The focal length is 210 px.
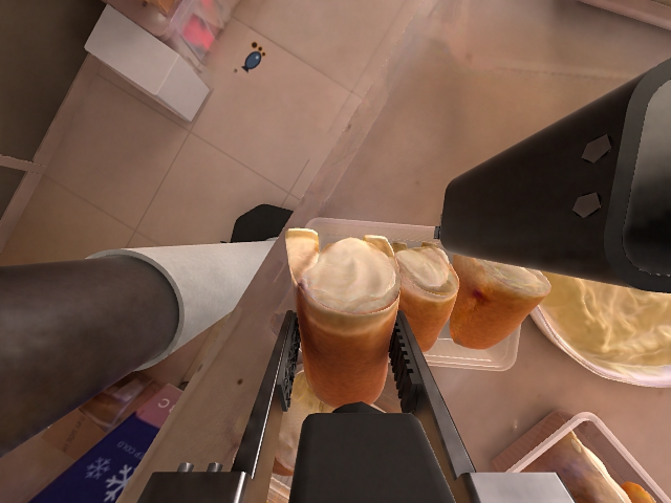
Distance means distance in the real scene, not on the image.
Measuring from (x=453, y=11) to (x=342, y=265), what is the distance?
0.949ft

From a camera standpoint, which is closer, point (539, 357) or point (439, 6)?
point (439, 6)

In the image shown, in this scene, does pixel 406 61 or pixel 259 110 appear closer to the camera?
pixel 406 61

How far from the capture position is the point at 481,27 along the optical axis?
21.0 cm

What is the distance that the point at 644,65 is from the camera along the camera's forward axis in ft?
0.693

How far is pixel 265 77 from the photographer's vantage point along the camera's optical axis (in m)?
1.075

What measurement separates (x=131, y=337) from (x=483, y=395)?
1.298 feet

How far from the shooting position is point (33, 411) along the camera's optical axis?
6.33 inches

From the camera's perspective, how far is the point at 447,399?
0.770 feet

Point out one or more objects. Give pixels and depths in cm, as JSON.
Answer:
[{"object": "white box", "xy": [168, 74], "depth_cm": 87.7}, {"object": "cream roll", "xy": [324, 282], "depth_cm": 9.6}]

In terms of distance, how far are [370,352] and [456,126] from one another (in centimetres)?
23.7

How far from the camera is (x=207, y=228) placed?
1127mm

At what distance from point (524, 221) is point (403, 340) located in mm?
67

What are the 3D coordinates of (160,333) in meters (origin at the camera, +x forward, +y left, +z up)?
(0.275, 0.228, -0.107)

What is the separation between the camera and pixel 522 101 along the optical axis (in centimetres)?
21.4

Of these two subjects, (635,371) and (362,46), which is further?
(362,46)

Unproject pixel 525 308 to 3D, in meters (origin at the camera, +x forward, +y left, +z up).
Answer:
(0.167, -0.151, -0.045)

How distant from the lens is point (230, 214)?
1121mm
